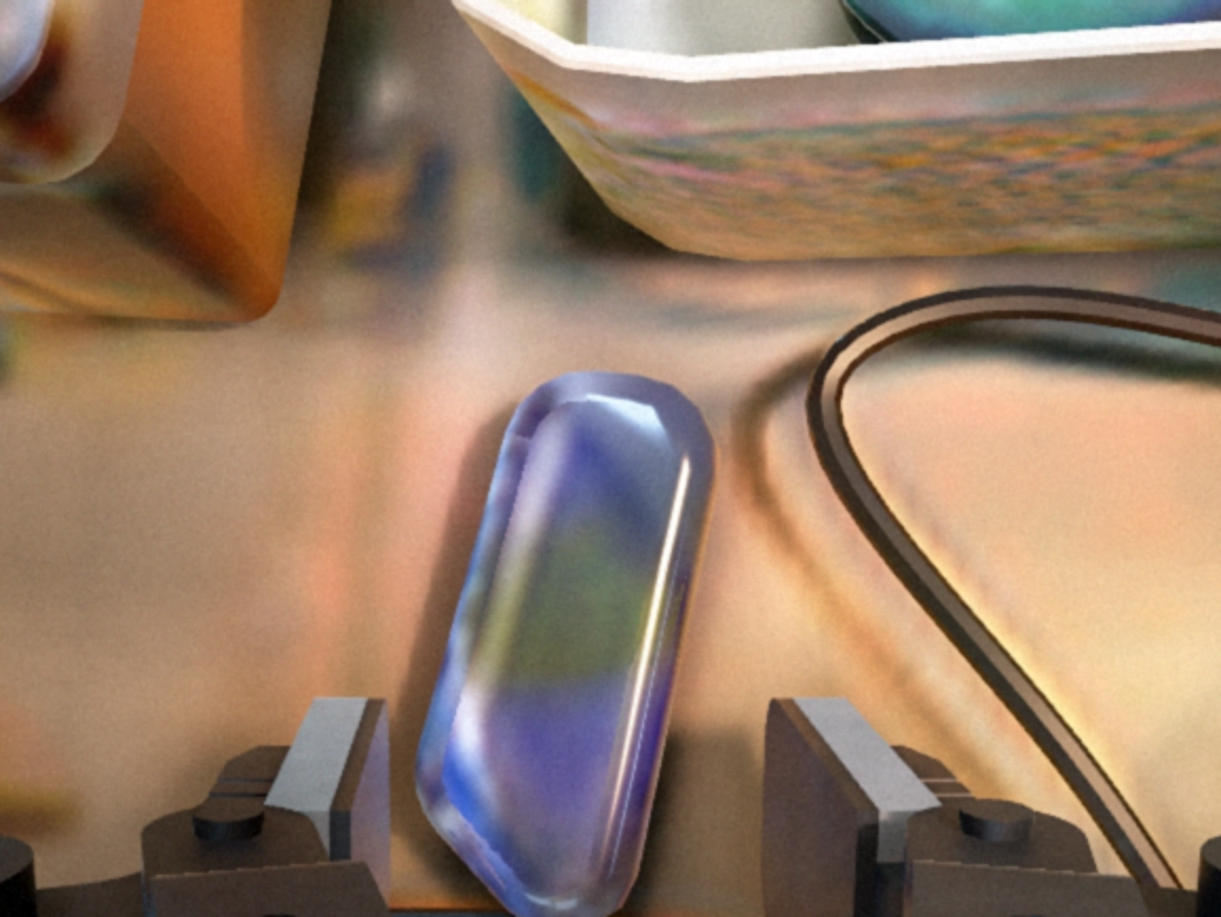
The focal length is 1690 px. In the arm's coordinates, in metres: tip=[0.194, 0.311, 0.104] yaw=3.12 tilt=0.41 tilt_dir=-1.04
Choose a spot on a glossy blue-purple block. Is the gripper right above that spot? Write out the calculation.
Glossy blue-purple block: at (569, 588)
Spot straight below the gripper: (598, 820)
Error right in the picture: about -0.002 m
Error up in the picture: about 0.023 m
Picture right, in the arm's axes = (cos(yaw), sin(yaw)) = (cos(3.12), sin(3.12)) = (-1.000, 0.022)
Picture up, in the arm's axes = (-sin(yaw), cos(yaw)) = (-0.022, -1.000)
Move = error right * picture right + error up * picture up = -0.002 * (-1.000, 0.022) + 0.023 * (-0.022, -1.000) = (0.001, -0.023) m
Goal = tip + move = (0.194, 0.311) + (0.001, -0.023) = (0.195, 0.288) m
Distance to move = sqrt(0.001^2 + (-0.023)^2) = 0.023 m
Lined up (within 0.02 m)? 0.023 >= 0.02, so no
